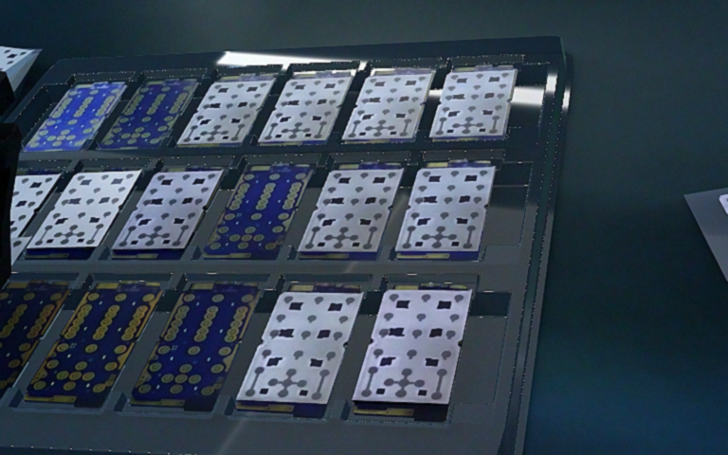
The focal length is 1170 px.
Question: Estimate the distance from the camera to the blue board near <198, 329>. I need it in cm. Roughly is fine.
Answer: 59 centimetres

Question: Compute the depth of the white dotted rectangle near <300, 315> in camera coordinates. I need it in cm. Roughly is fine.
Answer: 58 centimetres

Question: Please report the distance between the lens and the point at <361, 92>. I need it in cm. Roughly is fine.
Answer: 76 centimetres

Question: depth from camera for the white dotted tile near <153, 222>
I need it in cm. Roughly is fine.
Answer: 67 centimetres

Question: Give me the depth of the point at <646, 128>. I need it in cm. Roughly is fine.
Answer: 69 centimetres

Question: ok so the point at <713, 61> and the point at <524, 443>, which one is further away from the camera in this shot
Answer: the point at <713, 61>

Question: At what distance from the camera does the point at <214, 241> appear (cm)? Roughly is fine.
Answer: 65 centimetres

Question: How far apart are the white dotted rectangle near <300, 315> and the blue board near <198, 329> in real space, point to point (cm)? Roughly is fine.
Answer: 5 centimetres

